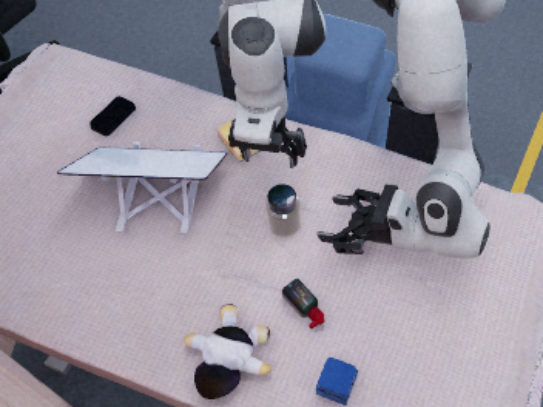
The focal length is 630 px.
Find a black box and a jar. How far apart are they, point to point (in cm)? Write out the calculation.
Black box: pixel (118, 107), depth ≈ 153.1 cm
Jar: pixel (290, 225), depth ≈ 135.0 cm
Gap in the image plane ≈ 52.0 cm
Depth gap = 153.1 - 135.0 = 18.1 cm
Distance = sqrt(gap in the image plane^2 + depth gap^2) = sqrt(52.0^2 + 18.1^2) = 55.1 cm
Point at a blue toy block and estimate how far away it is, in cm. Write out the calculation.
Location: (330, 384)
Edges: (329, 399), (344, 362)
Apparent span = sqrt((344 - 329)^2 + (399 - 362)^2) = 40 px
Real span ≈ 7.5 cm
Depth = focal length * real span / apparent span = 630 * 7.5 / 40 = 118.1 cm
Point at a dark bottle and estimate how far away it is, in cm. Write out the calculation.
Location: (295, 301)
Edges: (286, 285), (311, 309)
Apparent span = sqrt((311 - 286)^2 + (309 - 285)^2) = 35 px
Real span ≈ 7.1 cm
Depth = focal length * real span / apparent span = 630 * 7.1 / 35 = 127.8 cm
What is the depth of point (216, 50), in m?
1.686
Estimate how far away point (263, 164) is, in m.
1.489
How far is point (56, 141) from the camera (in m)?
1.497
